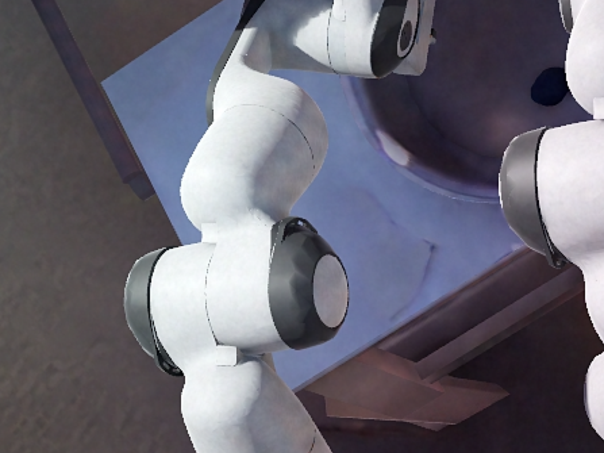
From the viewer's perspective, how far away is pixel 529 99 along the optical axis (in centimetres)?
281.3

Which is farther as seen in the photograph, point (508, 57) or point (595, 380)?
point (508, 57)

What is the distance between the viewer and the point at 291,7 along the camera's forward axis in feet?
8.36

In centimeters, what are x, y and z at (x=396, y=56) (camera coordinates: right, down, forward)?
(9.8, -17.6, 253.9)

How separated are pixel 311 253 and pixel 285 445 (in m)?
0.18

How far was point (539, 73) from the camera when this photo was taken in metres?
2.81

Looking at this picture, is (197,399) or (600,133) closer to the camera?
(600,133)

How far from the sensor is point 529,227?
2.10 m

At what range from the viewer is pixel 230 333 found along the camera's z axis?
2.26 metres

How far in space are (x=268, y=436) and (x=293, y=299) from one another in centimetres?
13.3

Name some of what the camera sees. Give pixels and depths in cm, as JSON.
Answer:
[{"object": "dark blue irregular sheet", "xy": [553, 91], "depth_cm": 279.2}]

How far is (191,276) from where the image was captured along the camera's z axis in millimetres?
2274

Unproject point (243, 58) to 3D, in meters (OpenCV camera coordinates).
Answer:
(-0.059, -0.169, 2.477)

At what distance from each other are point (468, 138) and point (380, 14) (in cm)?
35.3

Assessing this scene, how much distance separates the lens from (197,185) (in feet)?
7.49

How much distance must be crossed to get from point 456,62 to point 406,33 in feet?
1.04

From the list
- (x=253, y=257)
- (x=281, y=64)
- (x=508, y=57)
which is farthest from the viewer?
(x=508, y=57)

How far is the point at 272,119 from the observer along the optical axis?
7.626 feet
